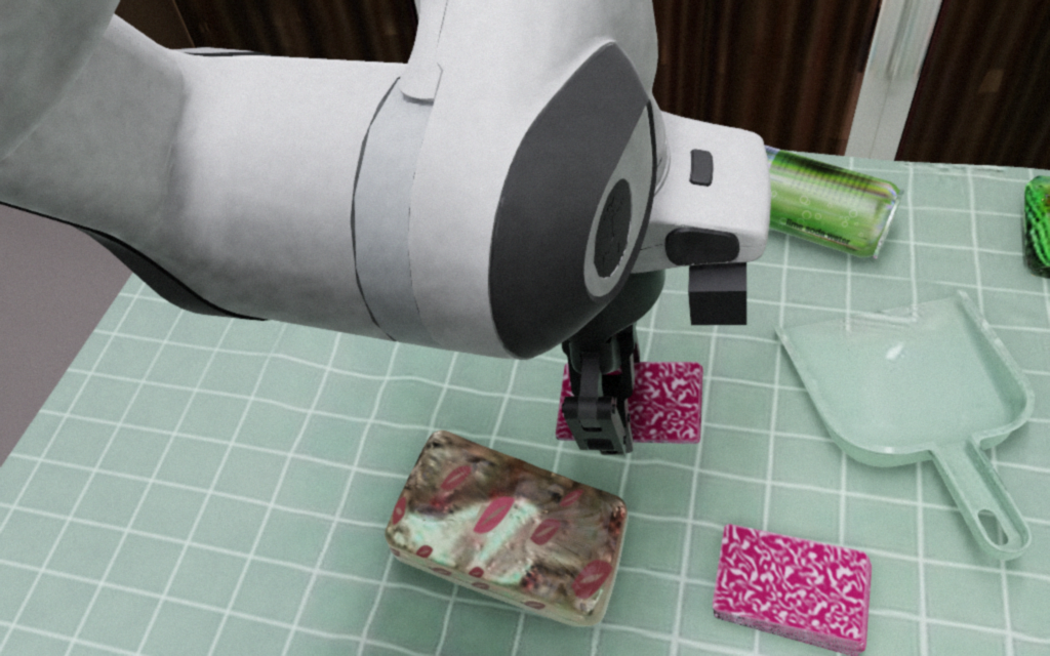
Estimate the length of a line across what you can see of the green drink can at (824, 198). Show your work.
Actual span ≈ 6.0 cm
Opposite edges: (812, 241), (835, 165)
Span in the image = √((835 - 812)² + (241 - 165)²) = 79 px
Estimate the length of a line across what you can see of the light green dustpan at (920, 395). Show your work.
Actual span ≈ 20.0 cm
Opposite edges: (863, 313), (1027, 547)
Span in the image = √((1027 - 863)² + (547 - 313)²) = 286 px
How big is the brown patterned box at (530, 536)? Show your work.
Actual span ≈ 14.8 cm
Opposite edges: (403, 488), (617, 570)
Span in the image = √((617 - 403)² + (570 - 488)²) = 229 px
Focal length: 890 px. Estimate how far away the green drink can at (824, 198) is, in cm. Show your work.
Depth = focal length × actual span / span in the image = 890 × 6.0 / 79 = 67.6 cm
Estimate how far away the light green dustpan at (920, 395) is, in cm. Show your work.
Depth = focal length × actual span / span in the image = 890 × 20.0 / 286 = 62.2 cm
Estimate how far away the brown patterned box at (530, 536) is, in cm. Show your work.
Depth = focal length × actual span / span in the image = 890 × 14.8 / 229 = 57.5 cm
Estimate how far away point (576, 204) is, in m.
0.263
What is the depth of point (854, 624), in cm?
53.0
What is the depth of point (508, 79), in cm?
26.4
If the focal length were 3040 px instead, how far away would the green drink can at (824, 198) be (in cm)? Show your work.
Depth = focal length × actual span / span in the image = 3040 × 6.0 / 79 = 230.9 cm
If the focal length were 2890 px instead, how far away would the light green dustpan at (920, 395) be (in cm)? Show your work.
Depth = focal length × actual span / span in the image = 2890 × 20.0 / 286 = 202.1 cm
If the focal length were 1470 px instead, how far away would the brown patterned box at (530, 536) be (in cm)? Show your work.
Depth = focal length × actual span / span in the image = 1470 × 14.8 / 229 = 95.0 cm
